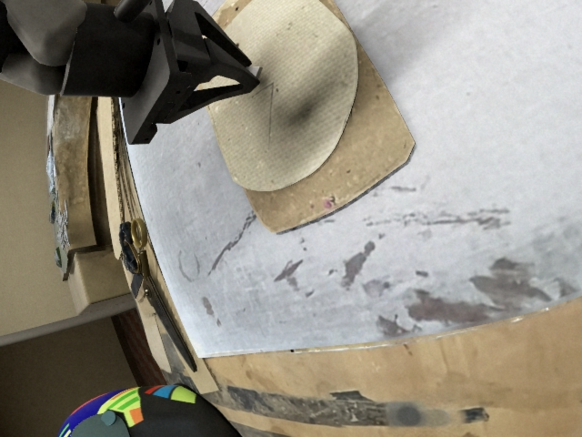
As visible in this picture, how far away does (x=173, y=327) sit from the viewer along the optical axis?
1.281 feet

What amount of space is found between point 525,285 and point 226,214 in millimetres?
257

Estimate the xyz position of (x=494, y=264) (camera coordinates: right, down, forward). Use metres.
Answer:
(0.118, 0.027, 0.144)

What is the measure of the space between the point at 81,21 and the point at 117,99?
46.0cm

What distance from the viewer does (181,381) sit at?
0.459m

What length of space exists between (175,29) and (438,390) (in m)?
0.293

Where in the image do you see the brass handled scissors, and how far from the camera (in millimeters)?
[140, 264], 417 millimeters

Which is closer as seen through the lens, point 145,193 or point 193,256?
point 193,256

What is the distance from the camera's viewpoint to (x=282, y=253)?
0.249 metres

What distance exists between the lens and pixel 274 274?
258 millimetres

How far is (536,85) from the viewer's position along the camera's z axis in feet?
0.372

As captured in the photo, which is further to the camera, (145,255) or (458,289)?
(145,255)

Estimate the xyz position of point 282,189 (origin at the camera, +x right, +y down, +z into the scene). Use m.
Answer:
(-0.007, -0.023, 0.235)

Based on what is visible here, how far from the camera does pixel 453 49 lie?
0.462 ft

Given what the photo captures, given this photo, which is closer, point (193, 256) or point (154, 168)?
point (193, 256)

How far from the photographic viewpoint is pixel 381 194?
0.187 m

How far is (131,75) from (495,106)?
0.668ft

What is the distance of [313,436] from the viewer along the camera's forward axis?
0.264 metres
